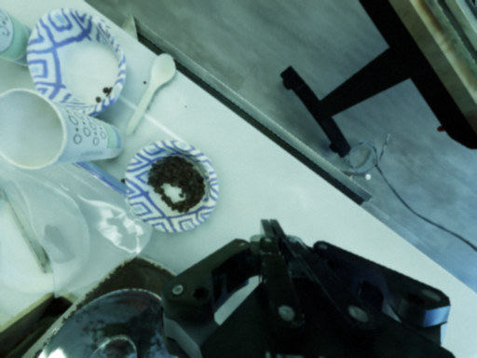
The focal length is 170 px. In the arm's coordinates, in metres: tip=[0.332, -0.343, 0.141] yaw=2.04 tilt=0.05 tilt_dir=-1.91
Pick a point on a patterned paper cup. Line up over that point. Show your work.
Patterned paper cup: pixel (42, 140)
Spot straight below the gripper: (255, 196)
Error right in the picture ≈ -0.304 m
Error up in the picture ≈ 0.082 m
Picture right, in the arm's axes = (cos(yaw), sin(yaw)) = (cos(2.04), sin(2.04)) = (-0.452, 0.892)
Picture up, in the arm's axes = (-sin(yaw), cos(yaw)) = (-0.892, -0.452)
Move = error right × picture right + error up × picture up = -0.304 × (-0.452, 0.892) + 0.082 × (-0.892, -0.452) = (0.064, -0.308) m
Target = tip + move = (0.332, -0.343) + (0.064, -0.308) = (0.396, -0.651) m
Length of the move = √(0.064² + (-0.308)²) = 0.315 m
Already lined up (within 0.02 m)? 0.315 ≥ 0.02, so no
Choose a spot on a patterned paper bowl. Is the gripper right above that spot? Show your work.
Patterned paper bowl: pixel (160, 220)
Spot straight below the gripper: (255, 196)
Error right in the picture ≈ -0.161 m
Error up in the picture ≈ -0.042 m
Picture right, in the arm's axes = (cos(yaw), sin(yaw)) = (cos(2.04), sin(2.04)) = (-0.452, 0.892)
Picture up, in the arm's axes = (-sin(yaw), cos(yaw)) = (-0.892, -0.452)
Move = error right × picture right + error up × picture up = -0.161 × (-0.452, 0.892) + (-0.042) × (-0.892, -0.452) = (0.110, -0.125) m
Target = tip + move = (0.332, -0.343) + (0.110, -0.125) = (0.442, -0.468) m
Length of the move = √(0.110² + (-0.125)²) = 0.167 m
Lined up (within 0.02 m)? 0.167 ≥ 0.02, so no
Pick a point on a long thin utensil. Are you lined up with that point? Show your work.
Long thin utensil: pixel (25, 237)
Spot straight below the gripper: (255, 196)
Error right in the picture ≈ -0.417 m
Error up in the picture ≈ -0.090 m
Picture right, in the arm's axes = (cos(yaw), sin(yaw)) = (cos(2.04), sin(2.04)) = (-0.452, 0.892)
Picture up, in the arm's axes = (-sin(yaw), cos(yaw)) = (-0.892, -0.452)
Move = error right × picture right + error up × picture up = -0.417 × (-0.452, 0.892) + (-0.090) × (-0.892, -0.452) = (0.269, -0.331) m
Target = tip + move = (0.332, -0.343) + (0.269, -0.331) = (0.601, -0.674) m
Length of the move = √(0.269² + (-0.331)²) = 0.427 m
Lined up (within 0.02 m)? 0.427 ≥ 0.02, so no
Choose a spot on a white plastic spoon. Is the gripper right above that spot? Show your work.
White plastic spoon: pixel (164, 74)
Spot straight below the gripper: (255, 196)
Error right in the picture ≈ -0.163 m
Error up in the picture ≈ 0.203 m
Picture right, in the arm's axes = (cos(yaw), sin(yaw)) = (cos(2.04), sin(2.04)) = (-0.452, 0.892)
Picture up, in the arm's axes = (-sin(yaw), cos(yaw)) = (-0.892, -0.452)
Move = error right × picture right + error up × picture up = -0.163 × (-0.452, 0.892) + 0.203 × (-0.892, -0.452) = (-0.107, -0.237) m
Target = tip + move = (0.332, -0.343) + (-0.107, -0.237) = (0.225, -0.580) m
Length of the move = √((-0.107)² + (-0.237)²) = 0.260 m
Lined up (within 0.02 m)? 0.260 ≥ 0.02, so no
